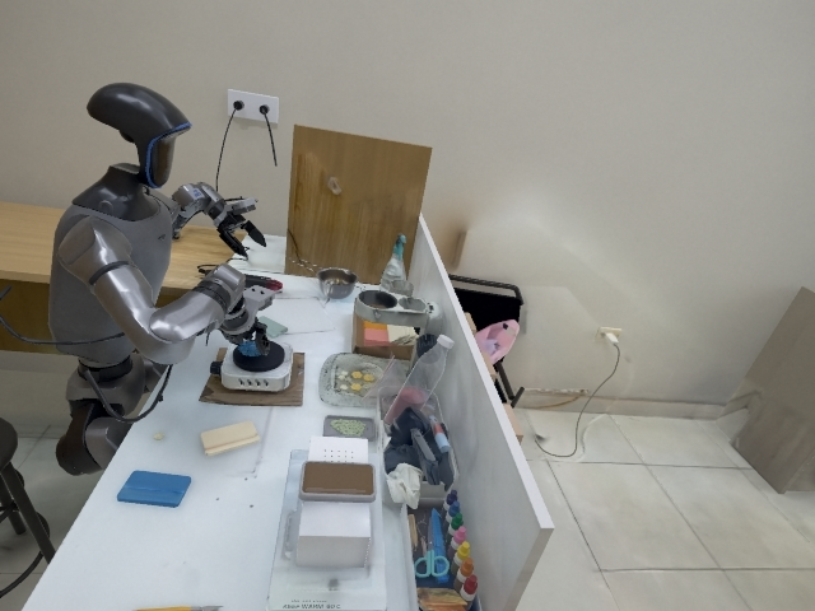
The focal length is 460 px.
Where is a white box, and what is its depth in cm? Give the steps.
Position in the image: (349, 527)
Edges: (299, 533), (370, 536)
Span in pixels = √((370 − 299)² + (536 − 533)²) = 71 px
Physical span ≈ 8.4 cm
Depth = focal length × physical span ÷ span in pixels = 460 × 8.4 ÷ 71 = 54.4 cm
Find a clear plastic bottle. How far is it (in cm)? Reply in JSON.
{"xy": [433, 371], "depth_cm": 85.5}
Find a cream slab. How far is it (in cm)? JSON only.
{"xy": [233, 435], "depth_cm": 83.2}
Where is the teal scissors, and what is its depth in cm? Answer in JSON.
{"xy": [429, 554], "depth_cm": 67.7}
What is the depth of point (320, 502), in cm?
58.5
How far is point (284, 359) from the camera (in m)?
0.99
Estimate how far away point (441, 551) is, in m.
0.69
